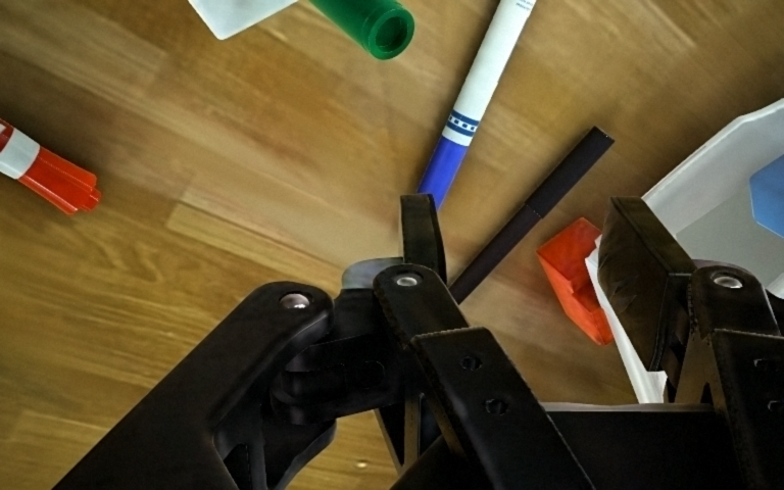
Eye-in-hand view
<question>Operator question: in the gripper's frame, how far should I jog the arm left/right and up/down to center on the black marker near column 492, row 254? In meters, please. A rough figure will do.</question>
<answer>0.03 meters right, 0.11 meters down.</answer>
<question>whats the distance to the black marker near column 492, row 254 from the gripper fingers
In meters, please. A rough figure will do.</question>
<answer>0.22 meters.</answer>
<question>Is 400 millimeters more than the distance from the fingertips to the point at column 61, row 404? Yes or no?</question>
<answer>Yes.</answer>
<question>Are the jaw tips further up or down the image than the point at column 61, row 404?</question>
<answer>Up.</answer>
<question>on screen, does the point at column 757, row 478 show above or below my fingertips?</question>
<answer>Below.</answer>
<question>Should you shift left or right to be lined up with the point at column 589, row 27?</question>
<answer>Right.</answer>
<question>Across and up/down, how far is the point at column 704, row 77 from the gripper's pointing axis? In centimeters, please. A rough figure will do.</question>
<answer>15 centimeters right, 3 centimeters down.</answer>
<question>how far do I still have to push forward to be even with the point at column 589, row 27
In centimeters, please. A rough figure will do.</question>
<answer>22 centimeters.</answer>
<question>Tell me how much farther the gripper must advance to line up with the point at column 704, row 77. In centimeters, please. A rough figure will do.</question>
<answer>25 centimeters.</answer>
